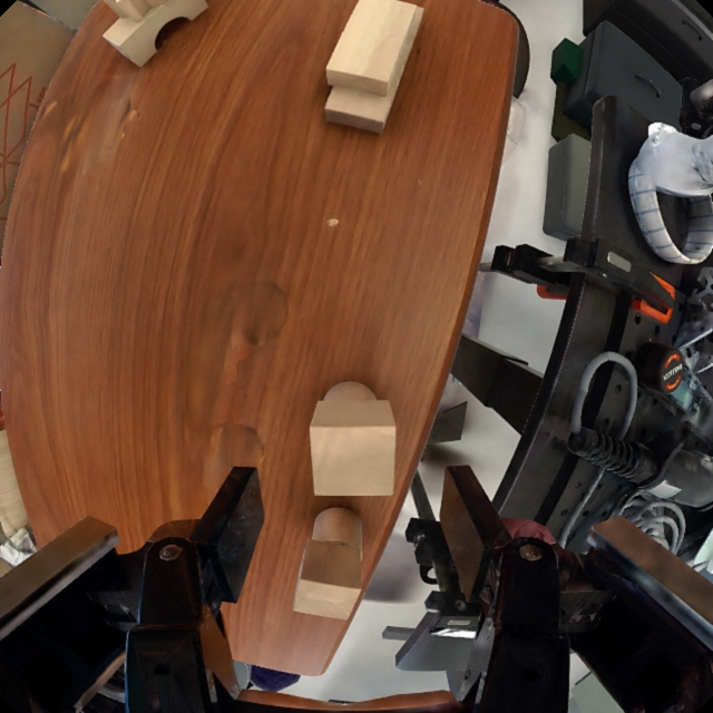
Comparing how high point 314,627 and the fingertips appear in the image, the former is lower.
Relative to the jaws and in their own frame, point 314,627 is 3 cm to the left, 20 cm down and 7 cm forward.
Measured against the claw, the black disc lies right.
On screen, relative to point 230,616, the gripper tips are higher.
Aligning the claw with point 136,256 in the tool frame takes 12 cm to the left and 9 cm up.
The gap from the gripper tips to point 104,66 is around 30 cm.
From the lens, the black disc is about 16 cm away.
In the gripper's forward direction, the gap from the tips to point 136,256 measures 7 cm.
